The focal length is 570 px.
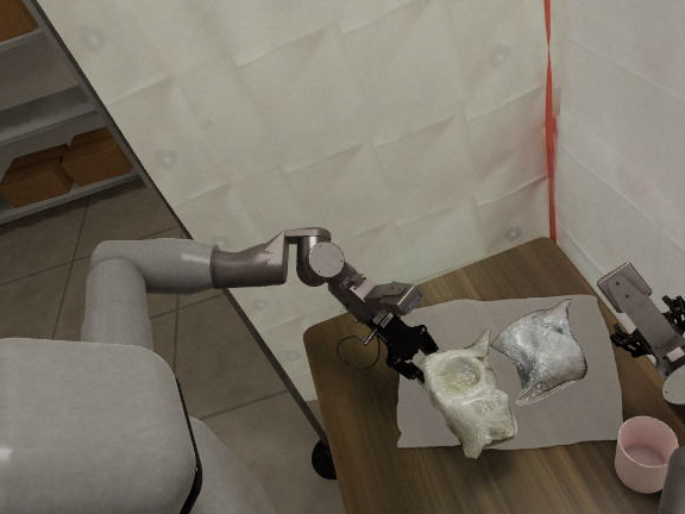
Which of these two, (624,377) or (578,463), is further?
(624,377)

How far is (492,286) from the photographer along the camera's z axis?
1.206m

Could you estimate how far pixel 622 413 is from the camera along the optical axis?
0.940m

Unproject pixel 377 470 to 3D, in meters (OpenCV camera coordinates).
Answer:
(0.062, 0.377, 0.999)

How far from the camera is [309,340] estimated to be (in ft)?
4.088

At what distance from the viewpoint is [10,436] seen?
33.8cm

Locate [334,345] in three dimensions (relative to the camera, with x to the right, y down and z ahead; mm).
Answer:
(-16, 190, 1217)

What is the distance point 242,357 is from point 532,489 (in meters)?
1.529

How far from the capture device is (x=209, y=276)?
916 mm

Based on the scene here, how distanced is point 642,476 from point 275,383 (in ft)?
4.903

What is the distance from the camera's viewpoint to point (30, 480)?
1.085 ft

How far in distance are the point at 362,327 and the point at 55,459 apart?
2.997ft

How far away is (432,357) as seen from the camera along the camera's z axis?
946 mm

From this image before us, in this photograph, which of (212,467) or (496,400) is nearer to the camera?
(212,467)

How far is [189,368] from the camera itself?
7.542 ft

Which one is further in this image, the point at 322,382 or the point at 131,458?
the point at 322,382

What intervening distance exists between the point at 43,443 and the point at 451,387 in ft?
2.195

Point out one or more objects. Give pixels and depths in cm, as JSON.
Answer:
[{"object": "crumpled shiny wrapping", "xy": [460, 374], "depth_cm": 94.1}, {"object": "pink mug", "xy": [651, 464], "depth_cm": 86.9}]
